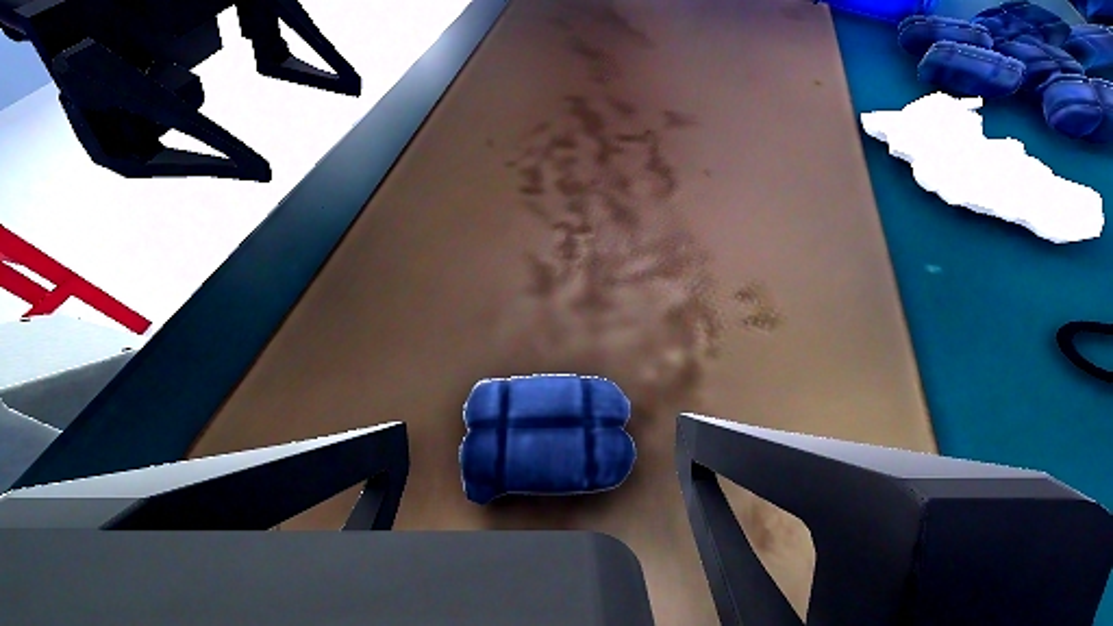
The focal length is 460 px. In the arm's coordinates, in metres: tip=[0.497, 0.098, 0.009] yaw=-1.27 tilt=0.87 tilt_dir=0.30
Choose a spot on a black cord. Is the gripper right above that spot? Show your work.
Black cord: pixel (1083, 364)
Spot straight below the gripper: (541, 447)
Offset right in the image: about 0.189 m
Offset up in the image: about 0.035 m
Image right, in the arm's axes = (cos(yaw), sin(yaw)) = (cos(-1.27), sin(-1.27)) = (0.296, -0.955)
Image up, in the arm's axes = (-sin(yaw), cos(yaw)) = (0.955, 0.296)
Move = offset right * image right + offset up * image up = 0.189 * (0.296, -0.955) + 0.035 * (0.955, 0.296) = (0.089, -0.170) m
Target = tip + move = (0.497, 0.098) + (0.089, -0.170) = (0.586, -0.072) m
Length of the move = sqrt(0.089^2 + (-0.170)^2) = 0.192 m
Lined up (within 0.02 m)? 0.192 >= 0.02, so no
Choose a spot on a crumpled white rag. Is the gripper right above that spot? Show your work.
Crumpled white rag: pixel (948, 144)
Spot straight below the gripper: (541, 447)
Offset right in the image: about 0.190 m
Offset up in the image: about 0.146 m
Image right, in the arm's axes = (cos(yaw), sin(yaw)) = (cos(-1.27), sin(-1.27)) = (0.296, -0.955)
Image up, in the arm's axes = (-sin(yaw), cos(yaw)) = (0.955, 0.296)
Move = offset right * image right + offset up * image up = 0.190 * (0.296, -0.955) + 0.146 * (0.955, 0.296) = (0.196, -0.138) m
Target = tip + move = (0.497, 0.098) + (0.196, -0.138) = (0.693, -0.040) m
Length of the move = sqrt(0.196^2 + (-0.138)^2) = 0.240 m
Lined up (within 0.02 m)? 0.240 >= 0.02, so no
